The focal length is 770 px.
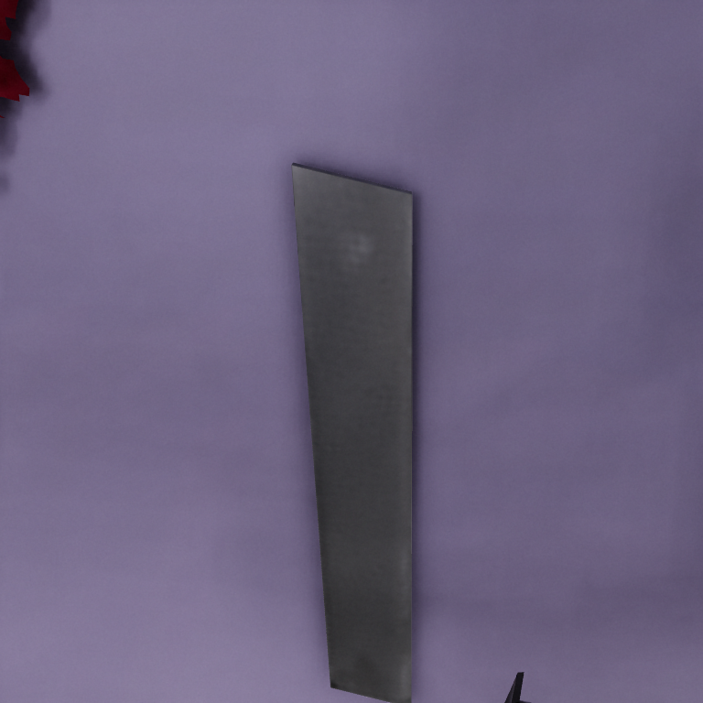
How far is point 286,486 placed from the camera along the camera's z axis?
128 millimetres

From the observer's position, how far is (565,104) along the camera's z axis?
0.097m

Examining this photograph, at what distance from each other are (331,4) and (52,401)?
2.92 inches

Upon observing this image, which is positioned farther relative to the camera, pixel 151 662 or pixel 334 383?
pixel 151 662

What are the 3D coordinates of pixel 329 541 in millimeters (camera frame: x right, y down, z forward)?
(-4, 32, 129)

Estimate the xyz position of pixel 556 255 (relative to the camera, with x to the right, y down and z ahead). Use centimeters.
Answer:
(2.8, -1.3, 10.6)

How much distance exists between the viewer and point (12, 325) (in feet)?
0.384

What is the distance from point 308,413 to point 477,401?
0.026 m

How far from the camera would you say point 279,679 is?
0.149 metres

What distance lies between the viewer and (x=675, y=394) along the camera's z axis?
0.377ft

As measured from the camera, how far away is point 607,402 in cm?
11.6

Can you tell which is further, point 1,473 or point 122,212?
point 1,473

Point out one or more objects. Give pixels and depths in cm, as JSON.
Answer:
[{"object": "grey metal blade", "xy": [373, 566], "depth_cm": 13.1}]

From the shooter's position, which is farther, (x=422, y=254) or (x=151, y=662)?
(x=151, y=662)

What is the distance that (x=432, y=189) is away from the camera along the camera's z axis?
10.3 cm

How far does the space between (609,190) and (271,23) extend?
0.159 ft

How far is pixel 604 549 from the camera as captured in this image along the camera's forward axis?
0.424ft
